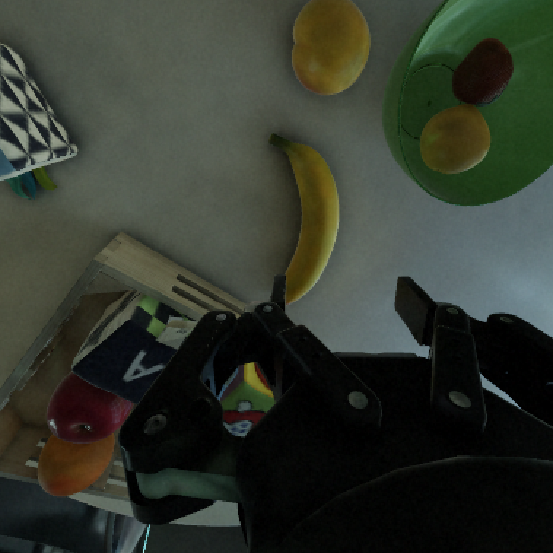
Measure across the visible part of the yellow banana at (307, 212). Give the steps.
Physical size ≈ 13.7 cm
Edges: (300, 144), (315, 282)
Apparent size = √((315 - 300)² + (282 - 144)²) = 139 px
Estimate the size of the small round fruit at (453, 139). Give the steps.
Physical size ≈ 5.8 cm
Edges: (444, 109), (464, 170)
Apparent size = √((464 - 444)² + (170 - 109)²) = 64 px
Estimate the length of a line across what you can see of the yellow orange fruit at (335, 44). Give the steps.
Physical size ≈ 5.3 cm
Edges: (295, 44), (370, 44)
Apparent size = 370 - 295 = 75 px
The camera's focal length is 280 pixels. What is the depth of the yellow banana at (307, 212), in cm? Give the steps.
Distance from the camera = focal length × physical size / apparent size = 280 × 13.7 / 139 = 27.6 cm
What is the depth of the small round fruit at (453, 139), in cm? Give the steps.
Distance from the camera = focal length × physical size / apparent size = 280 × 5.8 / 64 = 25.4 cm
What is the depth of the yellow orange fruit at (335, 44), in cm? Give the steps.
Distance from the camera = focal length × physical size / apparent size = 280 × 5.3 / 75 = 19.8 cm
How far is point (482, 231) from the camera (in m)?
0.343
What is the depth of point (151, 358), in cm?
23.2
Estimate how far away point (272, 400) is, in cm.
27.7
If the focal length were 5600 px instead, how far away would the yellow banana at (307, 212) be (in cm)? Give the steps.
Distance from the camera = focal length × physical size / apparent size = 5600 × 13.7 / 139 = 551.9 cm
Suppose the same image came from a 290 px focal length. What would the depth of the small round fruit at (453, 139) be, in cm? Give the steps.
Distance from the camera = focal length × physical size / apparent size = 290 × 5.8 / 64 = 26.3 cm
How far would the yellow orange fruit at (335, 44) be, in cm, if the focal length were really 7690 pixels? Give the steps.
Distance from the camera = focal length × physical size / apparent size = 7690 × 5.3 / 75 = 543.4 cm
